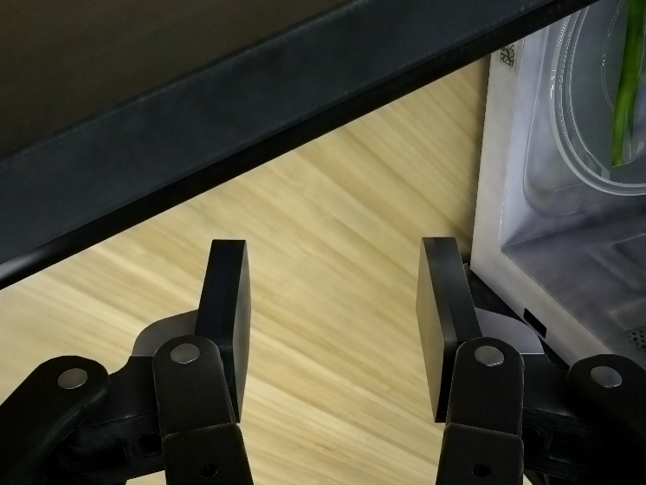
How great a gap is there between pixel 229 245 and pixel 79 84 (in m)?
0.061

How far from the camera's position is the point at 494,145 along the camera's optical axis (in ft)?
1.747

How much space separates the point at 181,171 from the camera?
0.192m

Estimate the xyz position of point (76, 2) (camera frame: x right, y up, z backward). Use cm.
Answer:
(-7.7, 7.5, -24.0)

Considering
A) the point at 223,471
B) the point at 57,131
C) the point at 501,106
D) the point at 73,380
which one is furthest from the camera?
the point at 501,106

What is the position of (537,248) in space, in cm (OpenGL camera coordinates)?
(15.6, -0.4, -56.3)

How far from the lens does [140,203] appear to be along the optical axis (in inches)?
7.57

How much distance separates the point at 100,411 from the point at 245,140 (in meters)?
0.085

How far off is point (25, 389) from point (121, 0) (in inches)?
5.57

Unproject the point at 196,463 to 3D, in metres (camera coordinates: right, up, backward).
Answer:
(-0.018, -0.031, -0.110)

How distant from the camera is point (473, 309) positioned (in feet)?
0.497

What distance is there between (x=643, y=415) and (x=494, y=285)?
0.464 meters

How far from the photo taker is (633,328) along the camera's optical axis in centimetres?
48.6

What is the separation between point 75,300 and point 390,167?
23.2 cm

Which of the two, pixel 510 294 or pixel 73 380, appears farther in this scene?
pixel 510 294

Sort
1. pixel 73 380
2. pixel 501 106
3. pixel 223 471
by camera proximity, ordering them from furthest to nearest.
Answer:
pixel 501 106 > pixel 73 380 > pixel 223 471

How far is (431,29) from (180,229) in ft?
1.087

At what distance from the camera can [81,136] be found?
0.581 ft

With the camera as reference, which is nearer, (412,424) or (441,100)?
(441,100)

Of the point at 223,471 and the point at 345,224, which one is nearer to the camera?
the point at 223,471

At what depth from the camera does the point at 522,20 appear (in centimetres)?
21.1

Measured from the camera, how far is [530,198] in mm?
556

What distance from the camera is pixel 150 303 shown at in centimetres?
52.6
